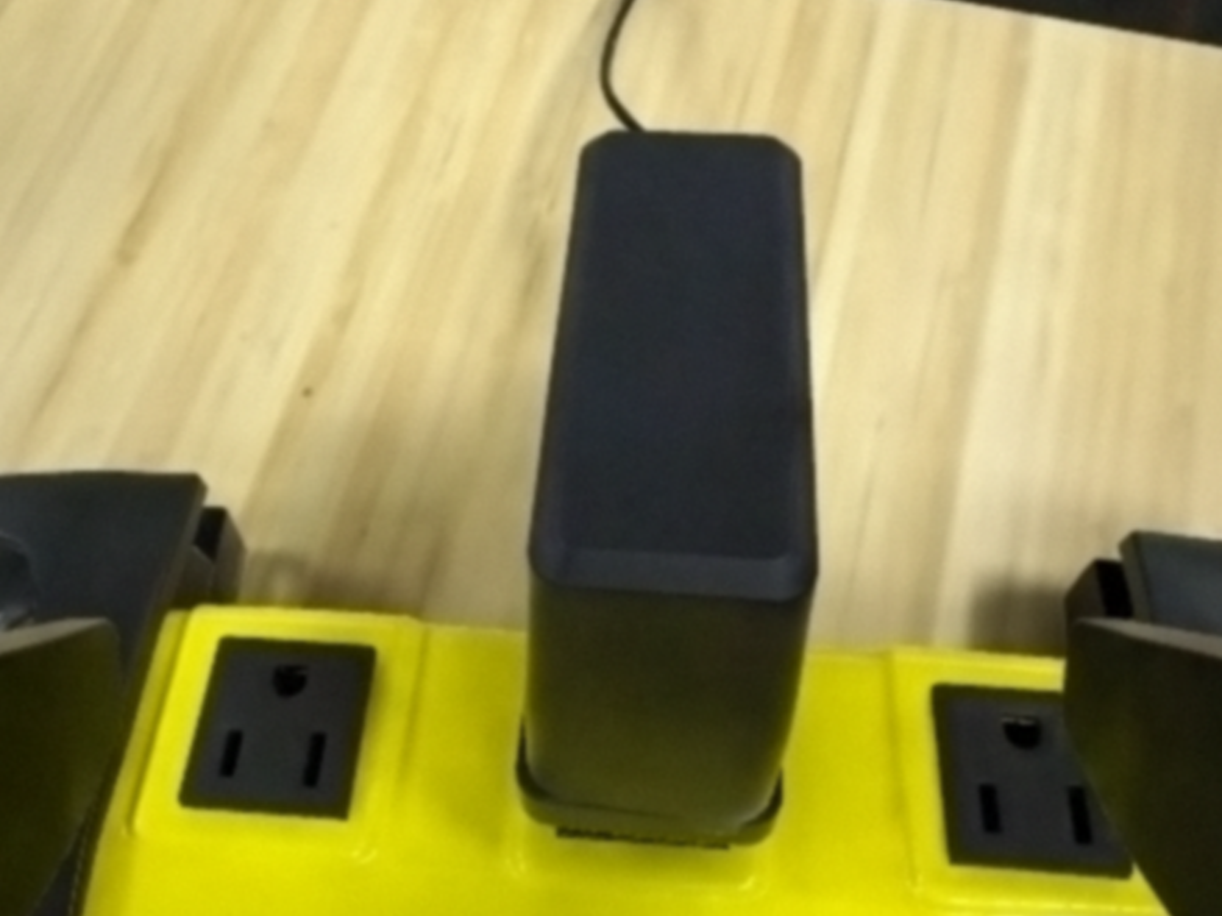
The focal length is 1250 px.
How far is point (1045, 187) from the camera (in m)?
0.28
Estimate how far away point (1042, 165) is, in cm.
28.3
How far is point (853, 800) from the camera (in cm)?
18.7
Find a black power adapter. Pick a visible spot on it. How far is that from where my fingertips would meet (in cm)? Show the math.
Where the fingertips would meet: pixel (591, 682), depth ≈ 11.6 cm
Black power adapter: pixel (700, 638), depth ≈ 13.1 cm
Forward = object depth - fingertip depth = 13.1 - 11.6 = 1.5 cm
Right of the fingertips ≈ 1.2 cm
Down from the fingertips ≈ -0.2 cm
Distance = sqrt(forward^2 + right^2 + down^2) = sqrt(1.5^2 + 1.2^2 + (-0.2)^2) = 1.9 cm
